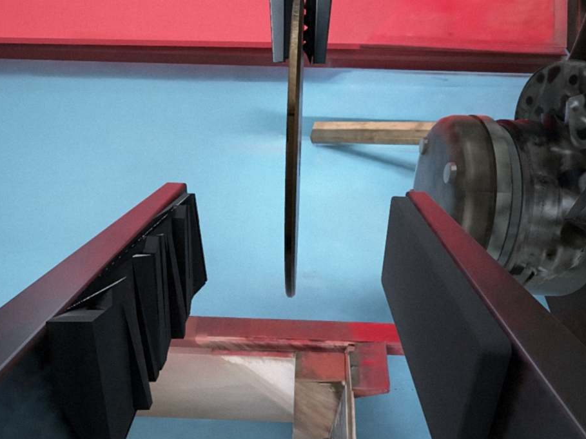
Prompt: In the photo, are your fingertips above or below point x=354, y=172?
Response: below

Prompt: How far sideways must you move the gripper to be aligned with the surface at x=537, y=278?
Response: 0.149 metres right

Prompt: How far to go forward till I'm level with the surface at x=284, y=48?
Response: 0.067 metres

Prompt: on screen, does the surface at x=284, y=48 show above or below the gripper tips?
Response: above

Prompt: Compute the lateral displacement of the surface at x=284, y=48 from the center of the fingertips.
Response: 0.005 metres left

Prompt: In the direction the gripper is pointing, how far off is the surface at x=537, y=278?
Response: 0.163 metres

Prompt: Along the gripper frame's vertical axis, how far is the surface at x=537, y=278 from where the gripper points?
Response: 0.096 metres down

